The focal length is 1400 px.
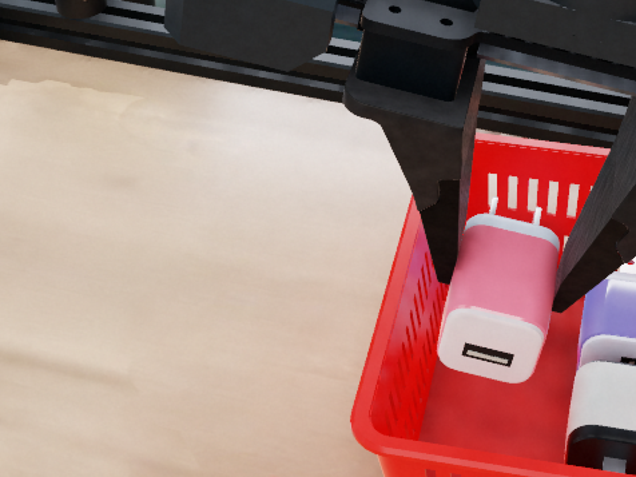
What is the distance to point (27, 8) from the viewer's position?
609 mm

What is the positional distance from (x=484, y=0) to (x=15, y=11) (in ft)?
1.18

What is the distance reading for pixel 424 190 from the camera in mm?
340

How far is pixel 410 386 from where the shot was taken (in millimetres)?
435

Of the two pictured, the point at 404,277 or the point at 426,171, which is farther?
the point at 404,277

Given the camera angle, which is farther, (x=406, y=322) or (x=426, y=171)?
(x=406, y=322)

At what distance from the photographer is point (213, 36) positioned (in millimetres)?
313

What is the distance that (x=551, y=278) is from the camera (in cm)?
36.8

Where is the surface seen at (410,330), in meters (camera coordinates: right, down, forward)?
(0.029, 0.028, 0.434)

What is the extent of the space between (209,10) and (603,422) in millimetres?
181

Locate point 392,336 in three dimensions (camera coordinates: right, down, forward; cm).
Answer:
(2.2, 2.8, 41.0)

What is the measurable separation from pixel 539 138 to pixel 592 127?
0.072 feet

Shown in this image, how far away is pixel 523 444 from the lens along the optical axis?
0.45 m

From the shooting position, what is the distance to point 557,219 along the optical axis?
48.6cm

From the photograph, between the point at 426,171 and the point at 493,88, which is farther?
the point at 493,88

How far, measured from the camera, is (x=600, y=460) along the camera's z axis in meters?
0.41

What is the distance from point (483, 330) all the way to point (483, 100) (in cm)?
21.4
